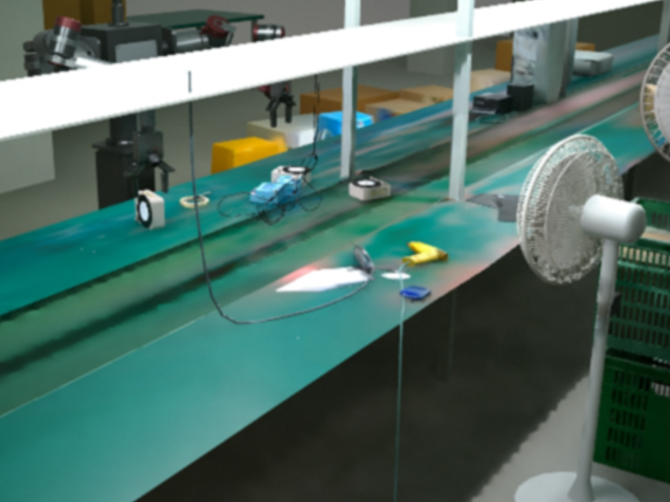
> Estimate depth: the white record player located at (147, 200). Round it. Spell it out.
Two hundred ninety-seven centimetres
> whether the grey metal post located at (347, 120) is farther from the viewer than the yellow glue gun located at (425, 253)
Yes
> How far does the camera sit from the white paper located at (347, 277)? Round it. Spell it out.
Two hundred sixty-seven centimetres
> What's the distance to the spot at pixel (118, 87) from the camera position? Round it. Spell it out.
Two hundred eighteen centimetres
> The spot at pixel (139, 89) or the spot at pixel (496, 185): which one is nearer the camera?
The spot at pixel (139, 89)
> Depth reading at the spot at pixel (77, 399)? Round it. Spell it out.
One hundred ninety-seven centimetres
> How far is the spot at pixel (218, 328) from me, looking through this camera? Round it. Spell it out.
Two hundred thirty-three centimetres
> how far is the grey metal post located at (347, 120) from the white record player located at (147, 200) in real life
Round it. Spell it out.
Ninety-two centimetres
